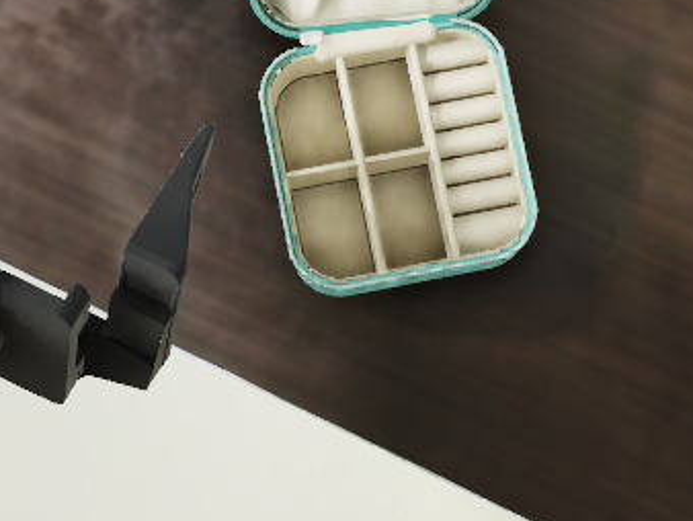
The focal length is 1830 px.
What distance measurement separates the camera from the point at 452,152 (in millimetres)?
691

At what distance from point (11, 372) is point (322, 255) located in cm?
14.6

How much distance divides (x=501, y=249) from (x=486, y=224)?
0.038ft

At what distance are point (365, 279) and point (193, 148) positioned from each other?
3.76 inches

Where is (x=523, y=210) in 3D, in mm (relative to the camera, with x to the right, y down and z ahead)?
(66, -19, 683)

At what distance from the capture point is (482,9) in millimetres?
690

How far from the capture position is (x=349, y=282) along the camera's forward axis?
67.6 centimetres

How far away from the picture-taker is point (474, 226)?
684 mm

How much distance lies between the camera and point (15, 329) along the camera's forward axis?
22.74 inches

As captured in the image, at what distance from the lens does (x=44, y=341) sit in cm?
57.6

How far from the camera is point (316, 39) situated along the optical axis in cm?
68.6

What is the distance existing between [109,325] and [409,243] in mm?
148

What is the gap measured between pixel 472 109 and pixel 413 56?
30 millimetres

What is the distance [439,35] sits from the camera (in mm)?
694

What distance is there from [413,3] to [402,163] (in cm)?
6.1

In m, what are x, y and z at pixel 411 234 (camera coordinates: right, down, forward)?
(0.025, -0.010, 0.705)

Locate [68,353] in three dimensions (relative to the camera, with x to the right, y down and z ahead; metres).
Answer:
(-0.087, 0.029, 0.576)

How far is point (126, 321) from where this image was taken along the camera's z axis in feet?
1.95
